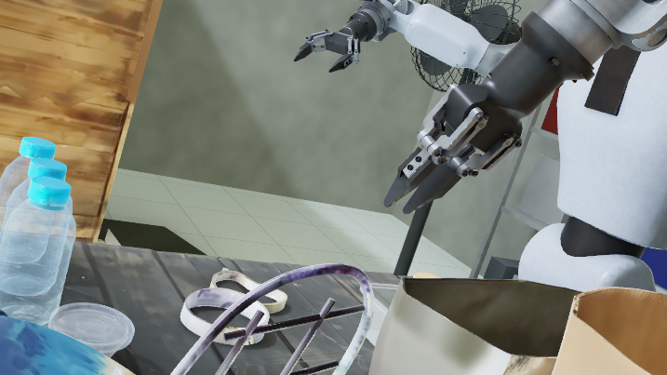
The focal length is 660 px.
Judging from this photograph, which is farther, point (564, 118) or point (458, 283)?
point (564, 118)

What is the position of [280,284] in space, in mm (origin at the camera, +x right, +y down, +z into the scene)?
(-21, 39, 268)

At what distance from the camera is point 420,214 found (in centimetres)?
203.2

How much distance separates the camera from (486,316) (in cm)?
68.6

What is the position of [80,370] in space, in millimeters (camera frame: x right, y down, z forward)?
(-164, 119, 434)

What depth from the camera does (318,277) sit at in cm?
89.1

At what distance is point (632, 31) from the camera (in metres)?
0.48

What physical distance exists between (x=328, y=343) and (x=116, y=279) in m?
0.23

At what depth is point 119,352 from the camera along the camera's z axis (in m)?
0.56

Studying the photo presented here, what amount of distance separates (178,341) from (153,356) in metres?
0.04

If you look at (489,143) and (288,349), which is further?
(288,349)

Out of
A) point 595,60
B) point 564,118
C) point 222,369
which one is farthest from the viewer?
point 564,118

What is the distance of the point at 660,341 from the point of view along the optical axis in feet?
1.78

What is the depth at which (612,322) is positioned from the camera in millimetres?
486

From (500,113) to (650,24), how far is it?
0.13m

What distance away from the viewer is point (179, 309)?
26.59 inches

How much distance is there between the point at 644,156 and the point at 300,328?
1.799ft
